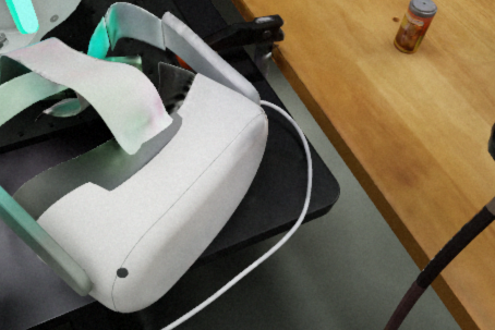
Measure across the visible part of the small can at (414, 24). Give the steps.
Physical span ≈ 2.8 cm
Edges: (402, 19), (427, 31)
Span in the image = sqrt((427 - 402)^2 + (31 - 19)^2) = 28 px
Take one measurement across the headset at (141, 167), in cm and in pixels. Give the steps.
Physical span ≈ 18.6 cm
Edges: (11, 50), (216, 235)
Span in the image = sqrt((216 - 11)^2 + (235 - 50)^2) = 276 px
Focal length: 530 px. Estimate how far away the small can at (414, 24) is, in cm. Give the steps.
Distance = focal length * physical span / span in the image = 530 * 2.8 / 28 = 53.0 cm
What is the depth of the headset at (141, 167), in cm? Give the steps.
Distance = focal length * physical span / span in the image = 530 * 18.6 / 276 = 35.7 cm
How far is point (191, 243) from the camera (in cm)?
34.8
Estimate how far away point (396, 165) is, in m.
0.466
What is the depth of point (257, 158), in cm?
40.2
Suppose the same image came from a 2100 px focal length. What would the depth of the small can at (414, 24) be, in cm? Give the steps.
Distance = focal length * physical span / span in the image = 2100 * 2.8 / 28 = 210.0 cm
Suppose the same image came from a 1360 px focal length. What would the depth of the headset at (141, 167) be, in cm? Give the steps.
Distance = focal length * physical span / span in the image = 1360 * 18.6 / 276 = 91.7 cm
